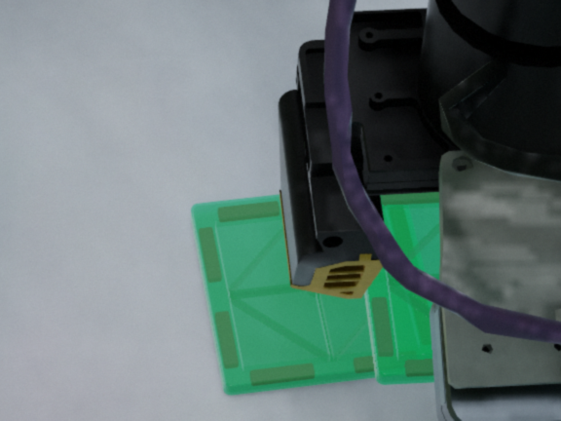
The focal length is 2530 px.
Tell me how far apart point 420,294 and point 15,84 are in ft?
1.073

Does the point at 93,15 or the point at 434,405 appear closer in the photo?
the point at 434,405

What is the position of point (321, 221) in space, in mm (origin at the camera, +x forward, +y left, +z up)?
(735, -12, -3)

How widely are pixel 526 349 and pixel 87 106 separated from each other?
0.259 meters

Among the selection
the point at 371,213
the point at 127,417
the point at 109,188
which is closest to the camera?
the point at 371,213

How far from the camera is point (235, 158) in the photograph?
0.889 m

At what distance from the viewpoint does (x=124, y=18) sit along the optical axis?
0.924m

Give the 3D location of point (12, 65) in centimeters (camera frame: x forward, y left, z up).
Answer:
(90.8, 9.6, 5.2)

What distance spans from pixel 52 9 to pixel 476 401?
295 mm

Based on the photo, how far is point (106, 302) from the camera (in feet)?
2.790

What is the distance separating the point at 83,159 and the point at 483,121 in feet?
0.722

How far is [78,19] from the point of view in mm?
922

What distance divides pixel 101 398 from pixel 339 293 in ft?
0.300

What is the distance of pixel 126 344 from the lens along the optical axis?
2.759ft

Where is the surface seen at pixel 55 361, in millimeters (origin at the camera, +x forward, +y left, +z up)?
(836, 75, -50)

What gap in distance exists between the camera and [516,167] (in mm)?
636

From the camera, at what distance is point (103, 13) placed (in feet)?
3.033

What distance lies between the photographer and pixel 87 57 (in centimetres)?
91.2

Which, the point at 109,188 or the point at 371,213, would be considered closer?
the point at 371,213

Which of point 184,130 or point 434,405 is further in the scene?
point 184,130

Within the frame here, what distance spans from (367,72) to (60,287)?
16.5cm

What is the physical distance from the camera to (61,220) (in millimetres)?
869

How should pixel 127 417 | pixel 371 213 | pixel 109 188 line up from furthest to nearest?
pixel 109 188 > pixel 127 417 > pixel 371 213
